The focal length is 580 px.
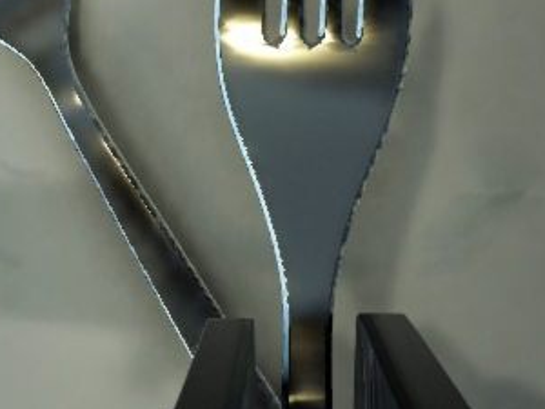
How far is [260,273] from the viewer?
12.8 cm

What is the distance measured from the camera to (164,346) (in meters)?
0.130

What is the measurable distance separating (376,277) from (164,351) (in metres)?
0.050

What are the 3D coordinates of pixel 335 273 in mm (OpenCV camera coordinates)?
(9, 10, 81)

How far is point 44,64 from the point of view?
114 millimetres

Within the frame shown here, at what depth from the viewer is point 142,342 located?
0.130 m

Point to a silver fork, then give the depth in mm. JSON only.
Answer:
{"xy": [307, 189], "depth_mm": 84}

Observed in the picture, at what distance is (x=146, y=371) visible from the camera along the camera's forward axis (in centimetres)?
13.1

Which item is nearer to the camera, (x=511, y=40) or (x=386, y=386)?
(x=386, y=386)

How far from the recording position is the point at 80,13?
0.121 meters

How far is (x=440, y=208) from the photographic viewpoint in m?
0.126

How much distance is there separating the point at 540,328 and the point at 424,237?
0.034 m

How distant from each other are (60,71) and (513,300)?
0.107 meters

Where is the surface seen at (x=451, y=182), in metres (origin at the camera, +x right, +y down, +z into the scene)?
(0.039, -0.005, 0.126)

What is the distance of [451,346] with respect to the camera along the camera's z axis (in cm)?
13.0

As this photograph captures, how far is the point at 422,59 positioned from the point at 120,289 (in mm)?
82
